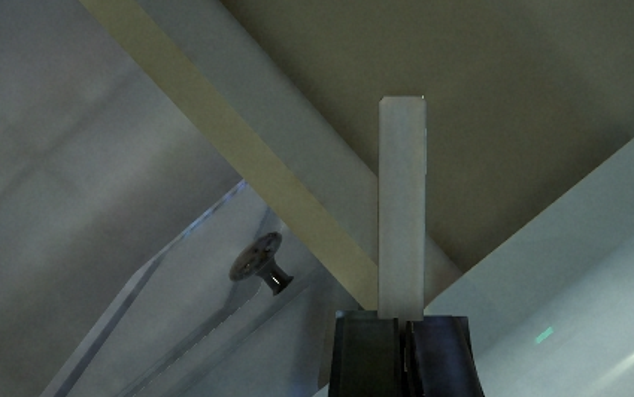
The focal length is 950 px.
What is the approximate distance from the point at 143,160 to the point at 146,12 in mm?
895

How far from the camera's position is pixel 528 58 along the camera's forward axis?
1.120 feet

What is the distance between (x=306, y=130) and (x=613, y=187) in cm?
13.3

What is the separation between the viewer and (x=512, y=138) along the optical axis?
349 millimetres

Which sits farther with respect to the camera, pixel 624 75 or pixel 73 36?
pixel 73 36

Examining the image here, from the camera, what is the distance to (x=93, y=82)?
3.643 ft

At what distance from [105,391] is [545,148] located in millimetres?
322

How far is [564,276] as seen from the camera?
0.589 feet

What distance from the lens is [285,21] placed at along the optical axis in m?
0.344

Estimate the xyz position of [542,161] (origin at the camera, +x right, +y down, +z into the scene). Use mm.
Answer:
(84, -14, 351)

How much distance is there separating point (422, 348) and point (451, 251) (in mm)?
264

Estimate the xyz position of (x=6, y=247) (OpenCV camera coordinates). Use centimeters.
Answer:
(-37.4, 5.8, 117.0)

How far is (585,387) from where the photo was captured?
0.166 m

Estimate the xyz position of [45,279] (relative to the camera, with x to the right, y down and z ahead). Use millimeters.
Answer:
(-330, 99, 1178)

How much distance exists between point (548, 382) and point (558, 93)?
19.6cm

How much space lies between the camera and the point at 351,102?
35.0 cm

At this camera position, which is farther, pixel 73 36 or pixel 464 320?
pixel 73 36

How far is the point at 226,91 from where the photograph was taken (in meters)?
0.259

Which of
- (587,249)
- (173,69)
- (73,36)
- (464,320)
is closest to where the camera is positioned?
(464,320)

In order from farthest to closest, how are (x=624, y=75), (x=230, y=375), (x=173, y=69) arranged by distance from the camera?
(x=230, y=375), (x=624, y=75), (x=173, y=69)

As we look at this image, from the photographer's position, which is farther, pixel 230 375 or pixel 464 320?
pixel 230 375

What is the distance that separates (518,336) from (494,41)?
187 millimetres

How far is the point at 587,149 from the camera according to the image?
348 millimetres
